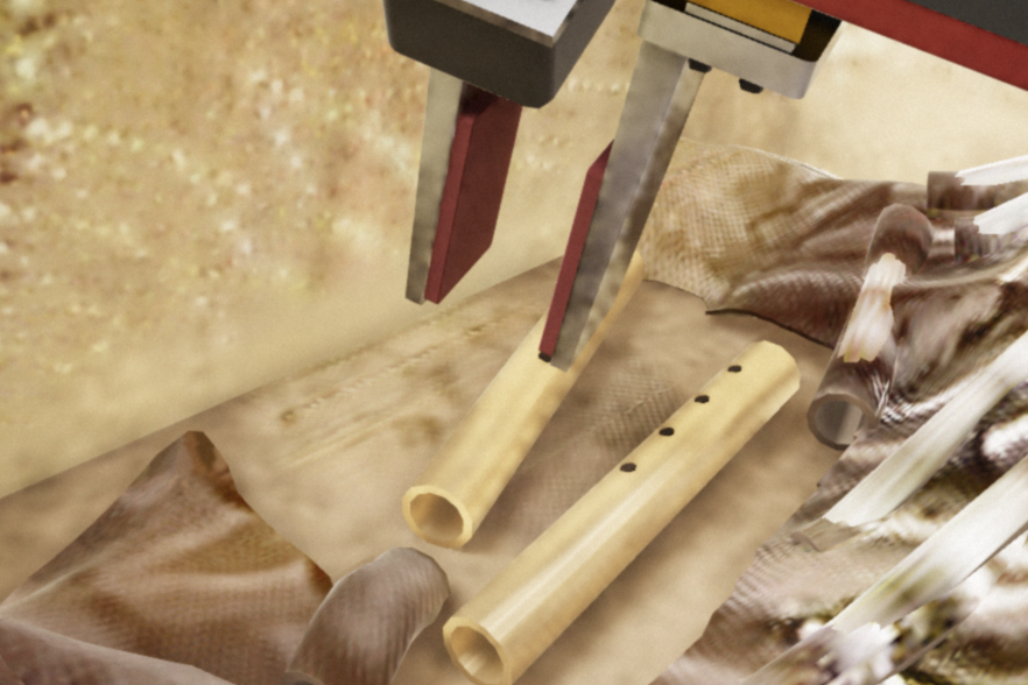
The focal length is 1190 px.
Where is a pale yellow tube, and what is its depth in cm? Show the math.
Position in the image: (712, 425)
Endpoints: (595, 484), (652, 539)
Size in pixels = √((652 − 595)² + (539 − 484)²) = 79 px
Physical size ≈ 1.5 cm
Depth = focal length × physical size ÷ size in pixels = 1190 × 1.5 ÷ 79 = 22.6 cm
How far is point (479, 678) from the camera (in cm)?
20.0
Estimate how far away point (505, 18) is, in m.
0.14
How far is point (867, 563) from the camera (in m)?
0.21
